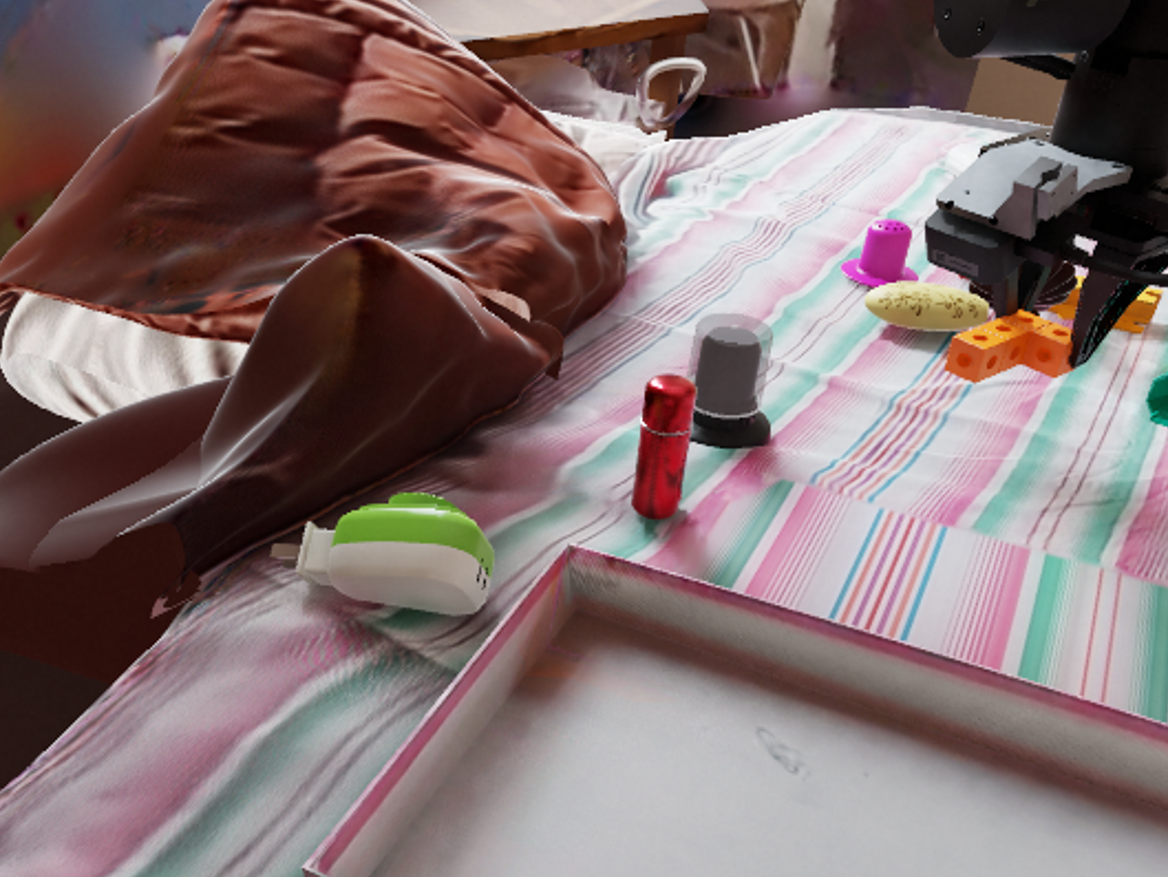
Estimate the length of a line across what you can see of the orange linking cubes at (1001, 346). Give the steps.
Physical span ≈ 6.1 cm
Opposite edges: (949, 350), (1070, 341)
Span in pixels = √((1070 − 949)² + (350 − 341)²) = 121 px
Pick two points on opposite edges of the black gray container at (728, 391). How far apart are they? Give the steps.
Physical span ≈ 7.3 cm
Opposite edges: (727, 448), (730, 314)
Span in pixels = √((730 − 727)² + (448 − 314)²) = 134 px
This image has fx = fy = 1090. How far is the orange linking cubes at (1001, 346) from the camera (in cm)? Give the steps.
Depth = focal length × physical span ÷ span in pixels = 1090 × 6.1 ÷ 121 = 55.0 cm
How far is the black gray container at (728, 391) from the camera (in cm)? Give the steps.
Depth = focal length × physical span ÷ span in pixels = 1090 × 7.3 ÷ 134 = 59.4 cm
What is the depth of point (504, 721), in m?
0.420
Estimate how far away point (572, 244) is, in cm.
70.8
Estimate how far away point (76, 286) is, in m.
0.728
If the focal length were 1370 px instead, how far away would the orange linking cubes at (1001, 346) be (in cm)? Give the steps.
Depth = focal length × physical span ÷ span in pixels = 1370 × 6.1 ÷ 121 = 69.1 cm
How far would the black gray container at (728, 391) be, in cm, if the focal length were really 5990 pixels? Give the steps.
Depth = focal length × physical span ÷ span in pixels = 5990 × 7.3 ÷ 134 = 326.3 cm
